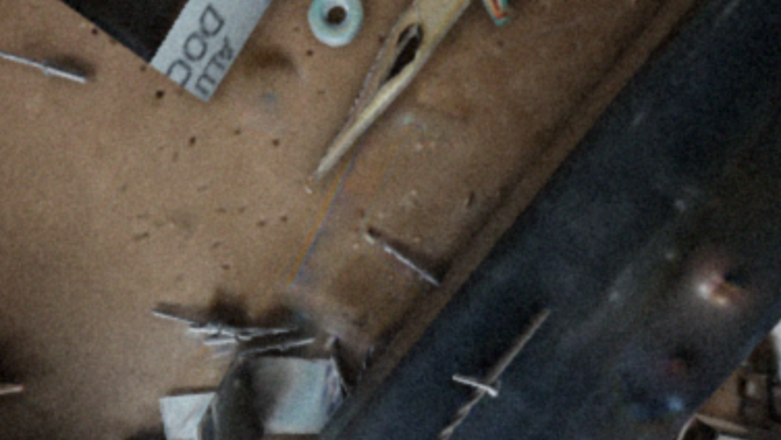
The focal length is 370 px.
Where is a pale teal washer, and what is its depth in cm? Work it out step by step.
Location: (349, 28)
Edge pixels: (307, 14), (363, 14)
Apparent size = 363 - 307 = 56 px
Physical size ≈ 2.6 cm
Depth = focal length * physical size / apparent size = 370 * 2.6 / 56 = 17.2 cm
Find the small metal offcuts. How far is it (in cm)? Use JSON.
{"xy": [227, 438], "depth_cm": 16.9}
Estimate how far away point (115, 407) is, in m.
0.196
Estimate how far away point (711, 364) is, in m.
0.148
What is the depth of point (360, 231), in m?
0.186
